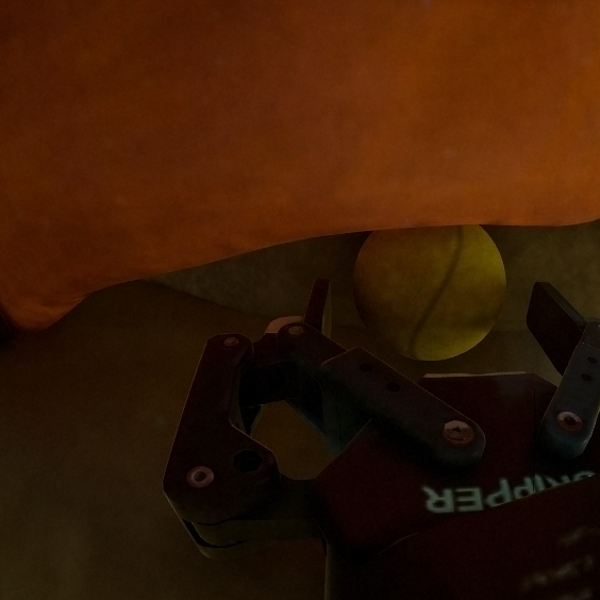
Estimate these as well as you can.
left or right of the jaws: the spot at pixel (267, 315) -> left
What is the distance that the fingertips are from the spot at pixel (249, 276) in mm? -> around 105 millimeters
What is the projected distance from the fingertips to the spot at pixel (267, 315) along the approach direction in mm? -> around 40 millimeters
Would you say the spot at pixel (520, 256) is left or right of the gripper? -> right
What's the range from the camera to the spot at pixel (520, 256) in mm? -> around 170 millimeters
Seen from my wrist camera, is the spot at pixel (520, 256) above or below my line, and how far in mm? -> up by 12 millimeters
